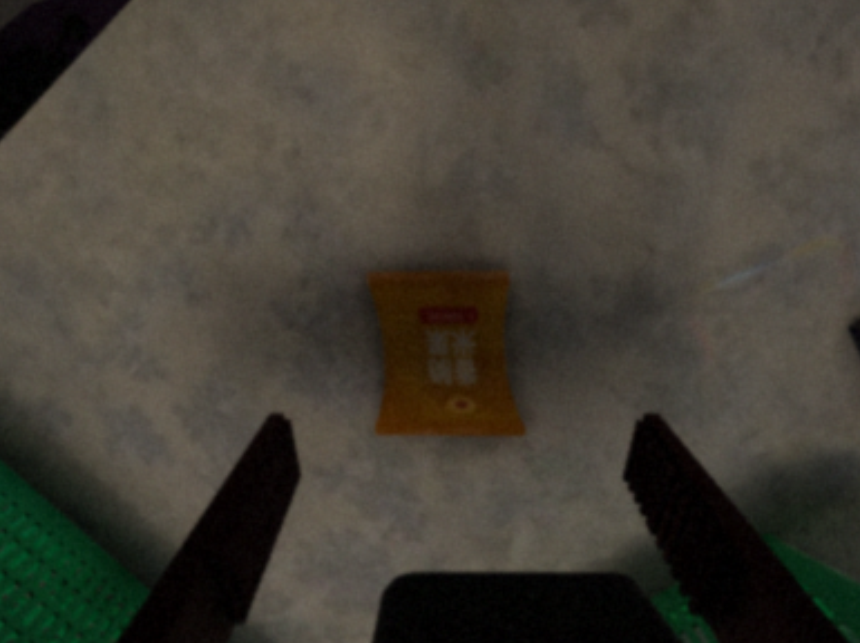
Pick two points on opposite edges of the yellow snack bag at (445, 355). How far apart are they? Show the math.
Real span ~ 7.9 cm
Opposite edges: (440, 270), (450, 435)
Apparent span = sqrt((450 - 440)**2 + (435 - 270)**2) = 165 px
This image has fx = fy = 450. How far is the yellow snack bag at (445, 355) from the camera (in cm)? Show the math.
Depth = focal length * real span / apparent span = 450 * 7.9 / 165 = 21.5 cm
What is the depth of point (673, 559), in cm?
10.3
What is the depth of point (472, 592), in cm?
3.7
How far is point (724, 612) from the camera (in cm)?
8.6
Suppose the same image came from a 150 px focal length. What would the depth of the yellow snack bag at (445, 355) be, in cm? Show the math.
Depth = focal length * real span / apparent span = 150 * 7.9 / 165 = 7.2 cm
